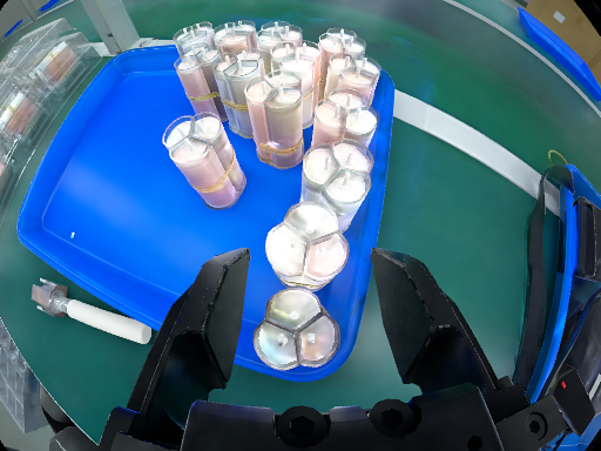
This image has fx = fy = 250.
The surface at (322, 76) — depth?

Approx. 171mm

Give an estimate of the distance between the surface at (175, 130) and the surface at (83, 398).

Approx. 242mm

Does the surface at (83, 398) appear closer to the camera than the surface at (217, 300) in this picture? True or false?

False

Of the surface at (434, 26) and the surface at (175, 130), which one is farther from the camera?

The surface at (434, 26)

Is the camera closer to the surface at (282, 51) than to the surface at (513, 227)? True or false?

True

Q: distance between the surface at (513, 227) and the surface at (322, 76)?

Approx. 216mm

